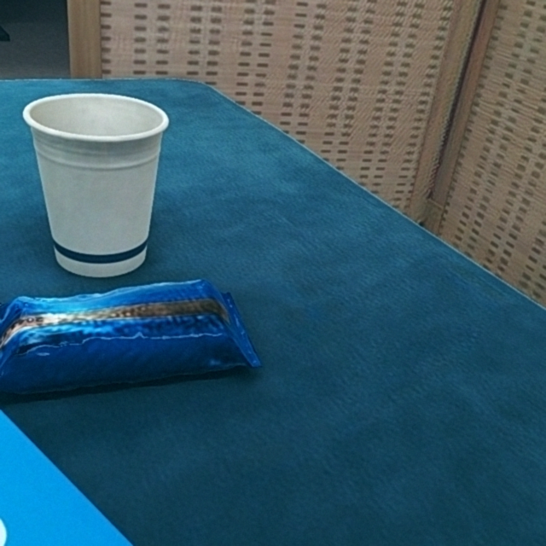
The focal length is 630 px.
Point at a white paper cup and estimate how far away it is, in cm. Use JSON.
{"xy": [82, 188], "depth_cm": 31.6}
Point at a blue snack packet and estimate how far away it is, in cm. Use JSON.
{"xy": [171, 328], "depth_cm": 27.6}
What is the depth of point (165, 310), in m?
0.28
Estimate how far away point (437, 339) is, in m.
0.34
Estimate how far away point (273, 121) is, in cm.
78.9
